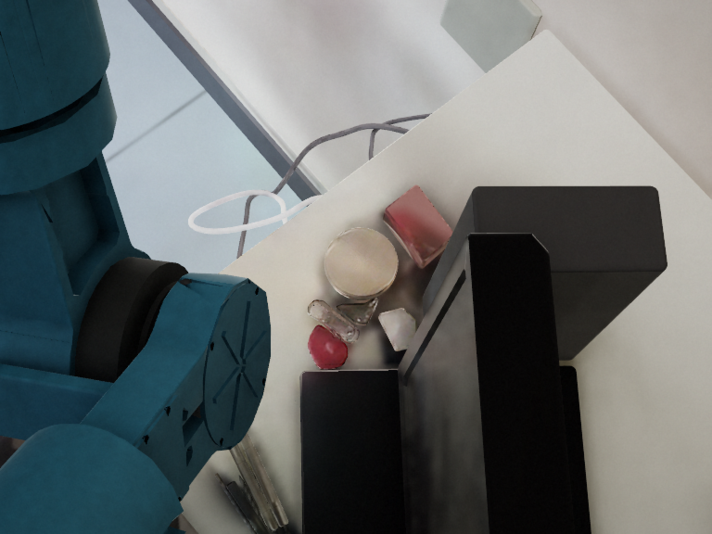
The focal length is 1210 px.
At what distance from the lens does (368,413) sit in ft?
2.377

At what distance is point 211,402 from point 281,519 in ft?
0.773

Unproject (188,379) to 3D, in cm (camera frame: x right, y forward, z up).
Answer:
(-6.4, 46.1, -4.3)

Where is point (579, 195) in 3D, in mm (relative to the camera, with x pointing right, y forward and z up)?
(110, 594, 35)

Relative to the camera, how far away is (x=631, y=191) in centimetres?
59.7

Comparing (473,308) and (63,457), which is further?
(473,308)

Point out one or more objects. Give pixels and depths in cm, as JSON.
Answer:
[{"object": "small whitish block", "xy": [400, 337], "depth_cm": 74.2}, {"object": "small red box", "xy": [407, 222], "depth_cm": 75.5}, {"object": "red rounded blob", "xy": [331, 346], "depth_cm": 74.2}, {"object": "dark grey cable", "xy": [394, 129], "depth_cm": 82.9}]

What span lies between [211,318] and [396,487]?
0.269m

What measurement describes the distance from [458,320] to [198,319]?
12.6 centimetres

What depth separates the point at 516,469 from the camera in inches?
18.76

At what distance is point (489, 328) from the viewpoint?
494 millimetres

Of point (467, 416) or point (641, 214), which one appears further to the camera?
point (641, 214)

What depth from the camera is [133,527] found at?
0.392 m

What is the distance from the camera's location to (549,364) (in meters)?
0.494

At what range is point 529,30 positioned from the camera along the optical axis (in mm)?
857

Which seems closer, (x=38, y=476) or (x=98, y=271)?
(x=38, y=476)

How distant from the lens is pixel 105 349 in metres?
0.483

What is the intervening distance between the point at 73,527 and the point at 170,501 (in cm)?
4.3
